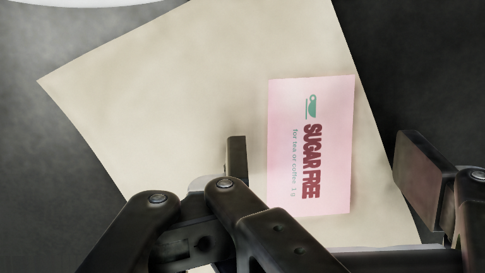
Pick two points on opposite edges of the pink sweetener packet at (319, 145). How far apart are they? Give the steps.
Physical span: about 3.3 cm
Edges: (267, 144), (351, 146)
Span in the image = sqrt((351 - 267)^2 + (146 - 144)^2) = 84 px
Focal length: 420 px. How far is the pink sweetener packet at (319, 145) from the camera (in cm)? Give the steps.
Distance = focal length * physical span / span in the image = 420 * 3.3 / 84 = 16.5 cm
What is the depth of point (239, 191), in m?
0.12
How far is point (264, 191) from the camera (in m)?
0.18
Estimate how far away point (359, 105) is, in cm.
16.3
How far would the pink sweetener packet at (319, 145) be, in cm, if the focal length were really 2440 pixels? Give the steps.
Distance = focal length * physical span / span in the image = 2440 * 3.3 / 84 = 95.9 cm
